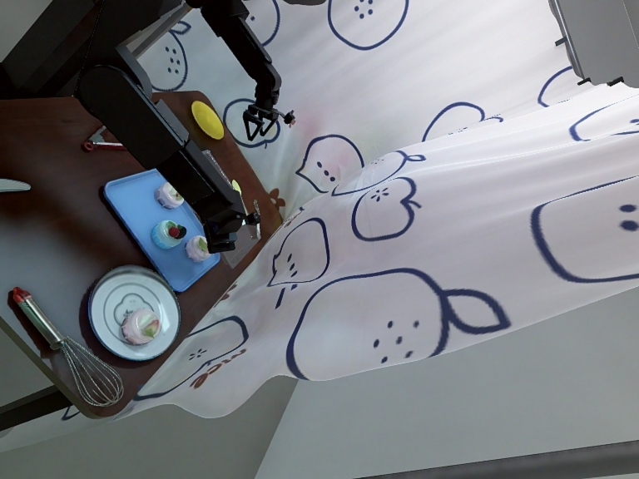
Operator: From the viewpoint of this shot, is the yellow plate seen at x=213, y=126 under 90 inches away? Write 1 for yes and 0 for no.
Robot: 1
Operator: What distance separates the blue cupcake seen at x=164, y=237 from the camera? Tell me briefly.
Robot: Roughly 33.7 inches from the viewpoint.
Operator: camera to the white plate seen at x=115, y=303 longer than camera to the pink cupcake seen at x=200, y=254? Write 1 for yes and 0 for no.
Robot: 0
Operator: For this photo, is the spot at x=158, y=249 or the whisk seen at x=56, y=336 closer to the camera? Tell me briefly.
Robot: The whisk seen at x=56, y=336, I think.
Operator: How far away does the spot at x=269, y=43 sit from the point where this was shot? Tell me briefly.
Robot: Roughly 48.4 inches.
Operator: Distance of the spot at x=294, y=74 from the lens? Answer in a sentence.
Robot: Its depth is about 48.6 inches.
